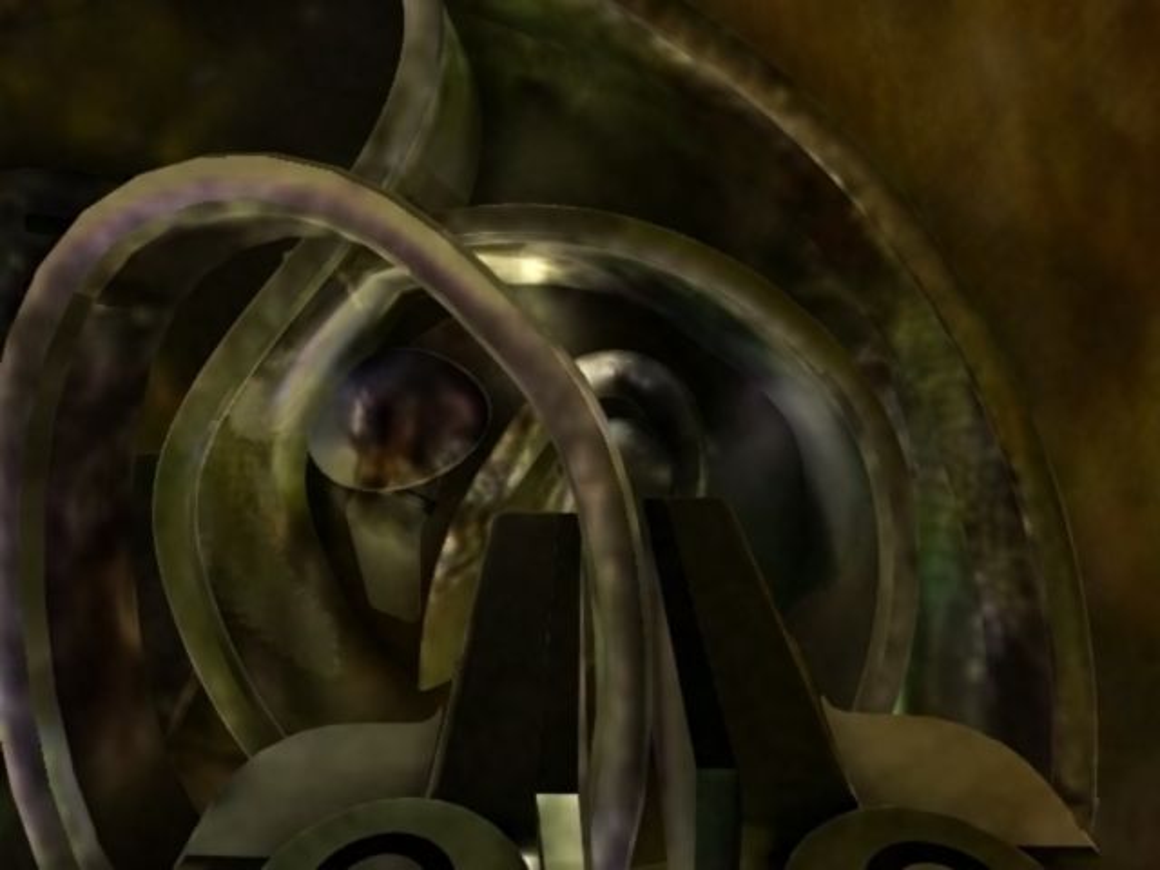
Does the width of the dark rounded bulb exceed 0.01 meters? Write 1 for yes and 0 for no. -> 1
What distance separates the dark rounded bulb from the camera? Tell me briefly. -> Along the camera's viewing axis, the dark rounded bulb is 0.141 meters out.
